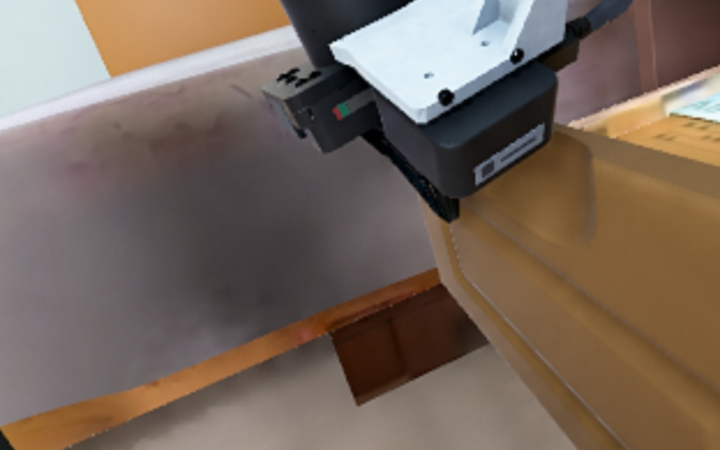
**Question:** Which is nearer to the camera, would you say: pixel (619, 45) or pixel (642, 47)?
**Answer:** pixel (642, 47)

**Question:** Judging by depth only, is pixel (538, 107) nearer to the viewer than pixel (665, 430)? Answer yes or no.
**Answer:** Yes

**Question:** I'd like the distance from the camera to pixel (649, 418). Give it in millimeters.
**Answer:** 157

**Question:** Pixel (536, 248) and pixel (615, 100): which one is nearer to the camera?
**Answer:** pixel (536, 248)

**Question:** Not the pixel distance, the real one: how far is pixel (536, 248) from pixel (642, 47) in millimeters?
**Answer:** 274

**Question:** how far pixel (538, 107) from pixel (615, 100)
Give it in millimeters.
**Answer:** 521

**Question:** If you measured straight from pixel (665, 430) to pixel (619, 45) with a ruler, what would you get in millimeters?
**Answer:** 516

